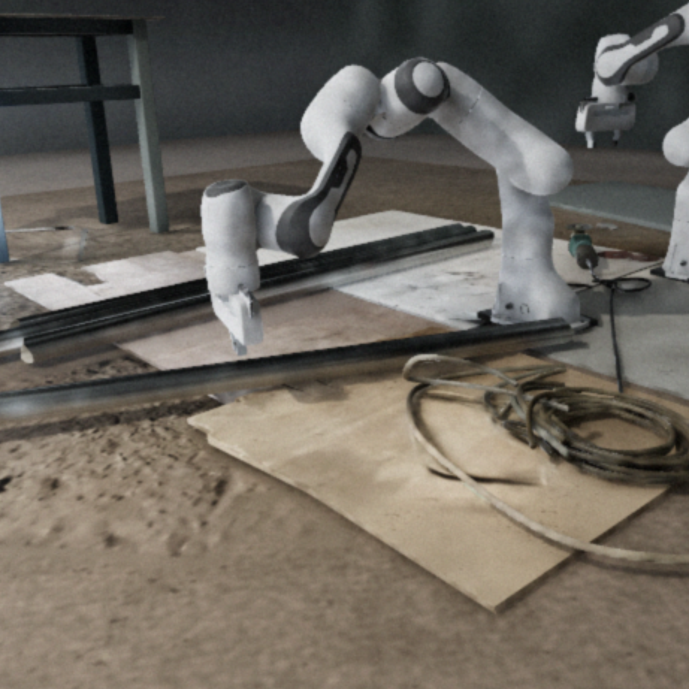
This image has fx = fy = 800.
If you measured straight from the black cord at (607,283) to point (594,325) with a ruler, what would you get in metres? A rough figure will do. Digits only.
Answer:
0.3
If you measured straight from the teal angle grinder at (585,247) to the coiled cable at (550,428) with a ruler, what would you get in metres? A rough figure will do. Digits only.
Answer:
1.2
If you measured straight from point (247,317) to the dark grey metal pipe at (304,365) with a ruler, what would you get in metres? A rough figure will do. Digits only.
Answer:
0.2
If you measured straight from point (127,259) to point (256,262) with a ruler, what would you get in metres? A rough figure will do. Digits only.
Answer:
1.2
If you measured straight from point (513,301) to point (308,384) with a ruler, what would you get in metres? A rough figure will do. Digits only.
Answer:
0.5
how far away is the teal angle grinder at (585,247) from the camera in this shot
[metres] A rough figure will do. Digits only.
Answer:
2.2
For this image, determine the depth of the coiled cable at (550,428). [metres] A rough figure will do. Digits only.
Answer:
1.2
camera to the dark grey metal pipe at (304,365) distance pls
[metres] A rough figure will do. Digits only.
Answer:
1.4
